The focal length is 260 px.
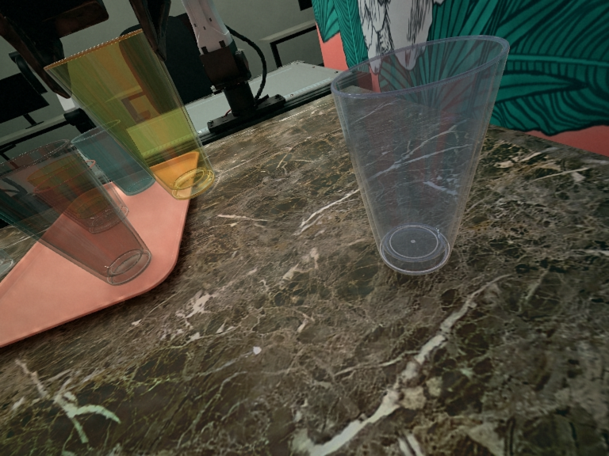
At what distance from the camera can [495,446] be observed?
0.413 feet

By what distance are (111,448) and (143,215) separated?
0.315 meters

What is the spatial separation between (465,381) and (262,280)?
167 mm

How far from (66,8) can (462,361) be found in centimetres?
40.4

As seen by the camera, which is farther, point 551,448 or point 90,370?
point 90,370

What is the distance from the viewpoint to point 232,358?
7.75 inches

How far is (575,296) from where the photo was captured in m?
0.164

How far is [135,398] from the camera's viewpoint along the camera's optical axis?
0.637 ft

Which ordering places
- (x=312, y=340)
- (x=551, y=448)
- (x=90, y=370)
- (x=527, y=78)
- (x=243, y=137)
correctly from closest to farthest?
(x=551, y=448) → (x=312, y=340) → (x=90, y=370) → (x=527, y=78) → (x=243, y=137)

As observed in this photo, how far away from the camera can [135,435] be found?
175 mm

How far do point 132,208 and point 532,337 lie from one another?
20.51 inches

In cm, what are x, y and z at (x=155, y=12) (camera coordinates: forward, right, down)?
(22.9, -12.9, -18.7)

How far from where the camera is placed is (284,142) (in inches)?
19.17

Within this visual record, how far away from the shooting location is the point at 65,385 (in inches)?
8.65

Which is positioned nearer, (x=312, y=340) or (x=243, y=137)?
(x=312, y=340)

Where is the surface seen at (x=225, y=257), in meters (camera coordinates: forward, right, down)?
(0.286, -0.085, 0.032)

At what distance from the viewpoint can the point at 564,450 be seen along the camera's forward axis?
119mm
